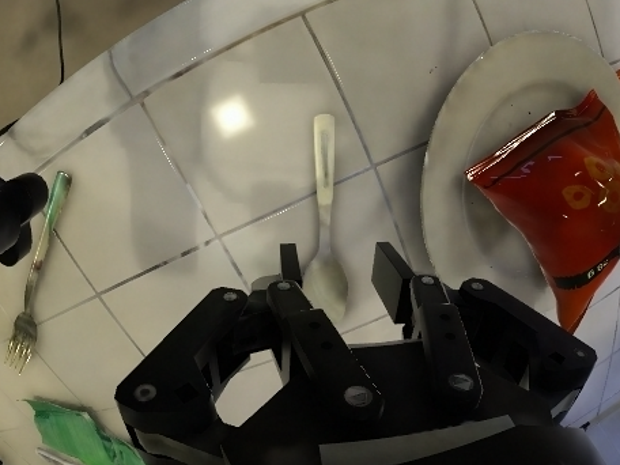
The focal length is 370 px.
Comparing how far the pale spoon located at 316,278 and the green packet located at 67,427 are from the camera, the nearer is the pale spoon.
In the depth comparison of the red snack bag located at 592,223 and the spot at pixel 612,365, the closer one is the red snack bag located at 592,223.
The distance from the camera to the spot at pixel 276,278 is 5.5 in.
